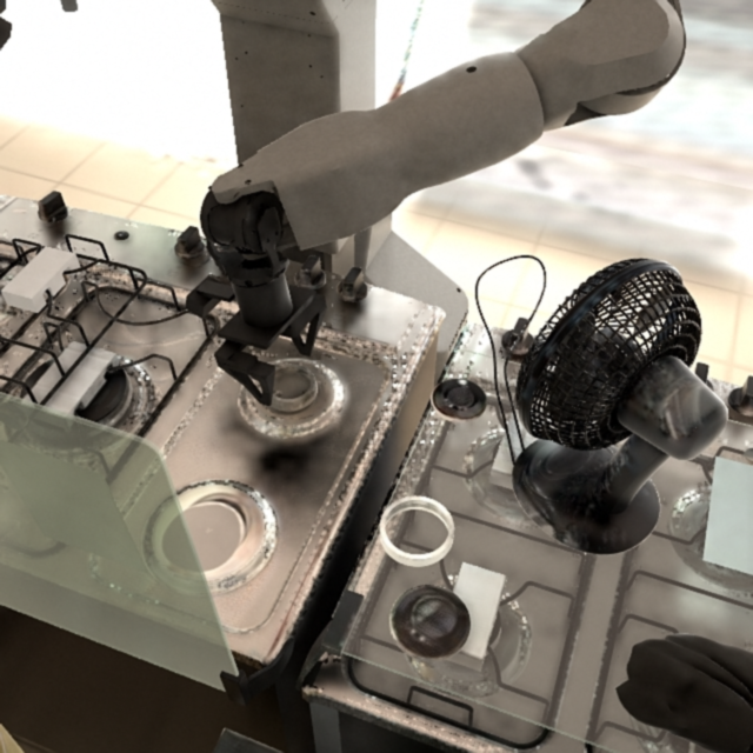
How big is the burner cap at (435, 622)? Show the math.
Actual size ≈ 7.4 cm
Endpoints: (389, 622), (470, 622)
Apparent size = 470 − 389 = 81 px
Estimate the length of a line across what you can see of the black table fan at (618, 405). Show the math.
Actual size ≈ 16.7 cm
Endpoints: (530, 344), (694, 458)
Apparent size = √((694 − 530)² + (458 − 344)²) = 200 px
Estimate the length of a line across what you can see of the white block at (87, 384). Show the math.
Actual size ≈ 3.7 cm
Endpoints: (71, 372), (96, 392)
Apparent size = √((96 − 71)² + (392 − 372)²) = 32 px
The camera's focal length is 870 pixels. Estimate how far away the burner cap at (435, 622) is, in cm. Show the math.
Distance = focal length × actual size / apparent size = 870 × 7.4 / 81 = 79.5 cm
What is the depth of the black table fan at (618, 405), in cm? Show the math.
Distance = focal length × actual size / apparent size = 870 × 16.7 / 200 = 72.6 cm
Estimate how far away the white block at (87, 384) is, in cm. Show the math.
Distance = focal length × actual size / apparent size = 870 × 3.7 / 32 = 100.6 cm
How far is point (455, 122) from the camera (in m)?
0.842
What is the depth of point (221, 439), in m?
1.008
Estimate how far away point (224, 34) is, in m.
1.244
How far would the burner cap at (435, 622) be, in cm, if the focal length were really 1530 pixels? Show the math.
Distance = focal length × actual size / apparent size = 1530 × 7.4 / 81 = 139.8 cm
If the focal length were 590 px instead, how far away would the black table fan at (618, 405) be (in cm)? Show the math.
Distance = focal length × actual size / apparent size = 590 × 16.7 / 200 = 49.3 cm
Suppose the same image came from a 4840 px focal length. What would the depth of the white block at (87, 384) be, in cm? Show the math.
Distance = focal length × actual size / apparent size = 4840 × 3.7 / 32 = 559.6 cm
